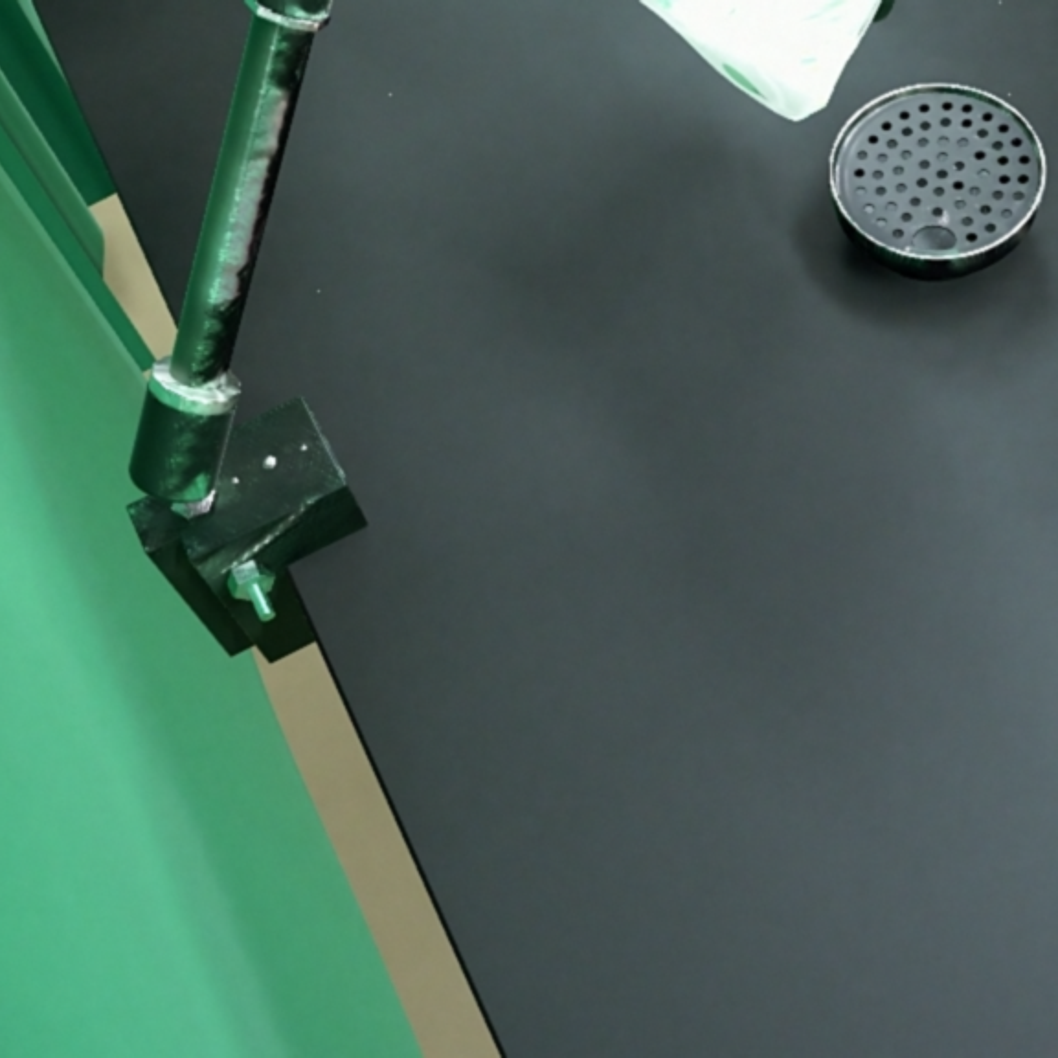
(1) distance camera the black jointed arm holder
(in centimetres) Round it. Tell me briefly.
Solution: Estimated at 68 centimeters.
(2) distance camera the black round disc
(in centimetres) Round it. Tell me briefly.
Solution: Estimated at 77 centimeters.
(3) narrower than 3.9 centimeters, the black round disc? Yes or no?
Solution: No
